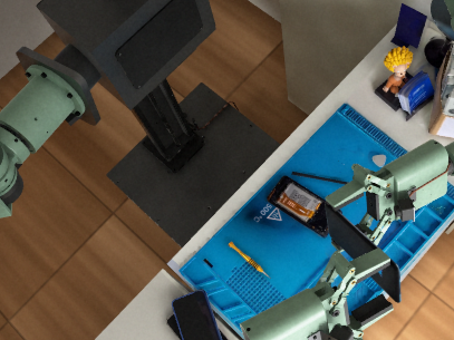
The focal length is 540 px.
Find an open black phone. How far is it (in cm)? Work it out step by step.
Location: (290, 192)
Edges: (295, 219), (313, 192)
Apparent size = √((313 - 295)² + (219 - 192)²) = 32 px
Real size ≈ 7.7 cm
Distance from the camera = focal length × real size / apparent size = 540 × 7.7 / 32 = 129.9 cm
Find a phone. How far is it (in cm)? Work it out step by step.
Location: (197, 339)
Edges: (180, 333), (216, 321)
Apparent size = √((216 - 180)² + (333 - 321)²) = 38 px
Real size ≈ 7.9 cm
Distance from the camera = focal length × real size / apparent size = 540 × 7.9 / 38 = 112.3 cm
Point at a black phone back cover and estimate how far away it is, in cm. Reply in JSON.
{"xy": [356, 239], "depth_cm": 71.4}
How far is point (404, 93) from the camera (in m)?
1.24
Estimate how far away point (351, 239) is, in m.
0.73
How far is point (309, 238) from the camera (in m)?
1.19
